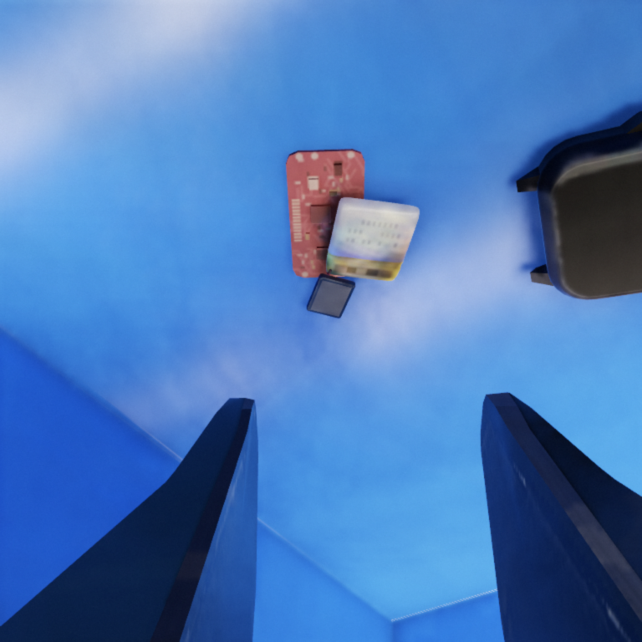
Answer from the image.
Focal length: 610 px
(1) Between pixel (437,535) and pixel (480,304), how far is it, in cm?
Solution: 10.5 centimeters
(2) Could you tell me how far apart pixel (216,250) and pixel (430,38) really are, in cm?
Solution: 6.3 centimeters
(3) Report the depth value at pixel (470,603). (Unit: cm)
Solution: 24.6 centimeters
(4) I'd like the distance from the camera to pixel (437,535). (Unit: cm)
Solution: 21.6 centimeters
(5) For this image, determine the depth of pixel (157,216). (Unit: cm)
Solution: 13.2 centimeters
(6) what is distance between pixel (470,603) and pixel (175,241)
(Unit: cm)
Solution: 19.5 centimeters
(7) Estimate how far from the lens pixel (216,250) is. (Unit: cm)
Solution: 13.8 centimeters
(8) More than 20 centimeters between the camera and pixel (480,304)?
Solution: No
